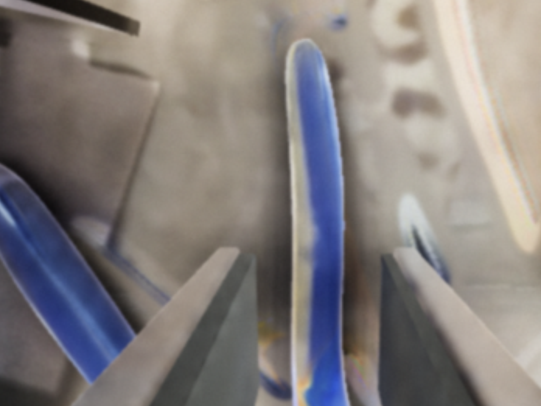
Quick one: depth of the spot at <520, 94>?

7.6 cm

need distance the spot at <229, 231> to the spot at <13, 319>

6.1 cm

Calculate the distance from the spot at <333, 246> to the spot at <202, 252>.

3.2 cm

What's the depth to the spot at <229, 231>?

9.5 cm

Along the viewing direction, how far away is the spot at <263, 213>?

9.3 cm

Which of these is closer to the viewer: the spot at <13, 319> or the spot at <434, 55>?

The spot at <434, 55>

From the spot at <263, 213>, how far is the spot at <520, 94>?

5.7 cm

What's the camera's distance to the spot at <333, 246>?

8.1 cm

